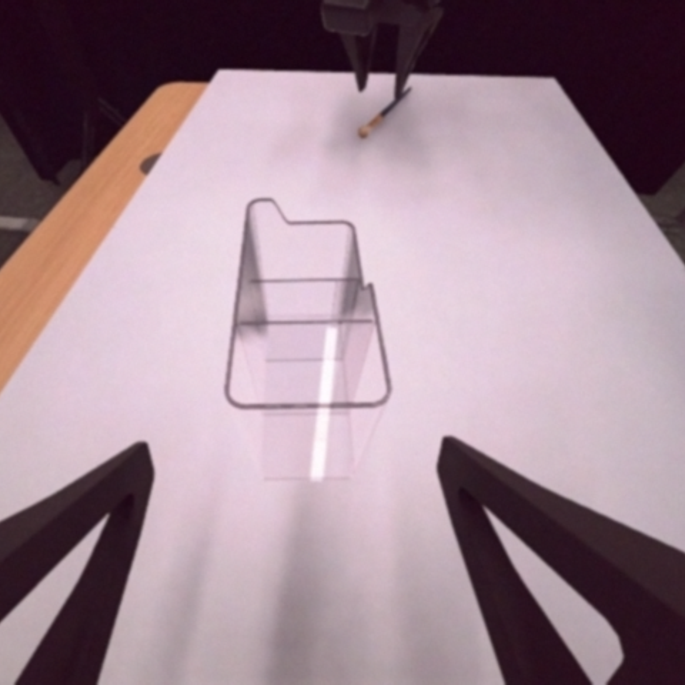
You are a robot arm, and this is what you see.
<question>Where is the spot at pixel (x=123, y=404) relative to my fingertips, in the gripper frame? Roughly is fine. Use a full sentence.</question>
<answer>The fingertips will meet the spot at pixel (x=123, y=404) after a gripper-frame move of 0.11 m left, 0.06 m down and 0.11 m forward.</answer>
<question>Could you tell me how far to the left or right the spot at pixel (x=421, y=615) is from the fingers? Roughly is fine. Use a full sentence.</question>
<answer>The lateral offset of the spot at pixel (x=421, y=615) from the gripper fingertips is 0.06 m right.</answer>
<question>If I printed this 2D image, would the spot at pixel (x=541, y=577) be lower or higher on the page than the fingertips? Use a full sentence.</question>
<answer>In the 2D image, the spot at pixel (x=541, y=577) appears lower than the fingertips.</answer>
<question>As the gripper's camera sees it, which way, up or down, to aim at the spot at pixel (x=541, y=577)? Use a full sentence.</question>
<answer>As shown by the wrist cam, the gripper reaches the spot at pixel (x=541, y=577) in aim by moving down.</answer>
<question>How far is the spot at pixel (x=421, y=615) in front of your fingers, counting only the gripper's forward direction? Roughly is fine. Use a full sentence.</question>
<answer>The forward offset of the spot at pixel (x=421, y=615) from the gripper's fingertips along the approach axis is 0.01 m.</answer>
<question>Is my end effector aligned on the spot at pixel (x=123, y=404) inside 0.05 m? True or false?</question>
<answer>False</answer>
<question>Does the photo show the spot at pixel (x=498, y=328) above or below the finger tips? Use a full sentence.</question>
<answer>In the photo, the spot at pixel (x=498, y=328) is above the finger tips.</answer>
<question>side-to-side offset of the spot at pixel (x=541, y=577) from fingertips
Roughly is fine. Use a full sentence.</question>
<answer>In the left-right direction, the spot at pixel (x=541, y=577) is displaced from the claw by 0.12 m right.</answer>
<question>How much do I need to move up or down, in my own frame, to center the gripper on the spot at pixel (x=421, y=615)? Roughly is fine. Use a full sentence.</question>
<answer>On the wrist cam picture, the spot at pixel (x=421, y=615) is away from where the fingers aim, vertically, by 0.11 m down.</answer>
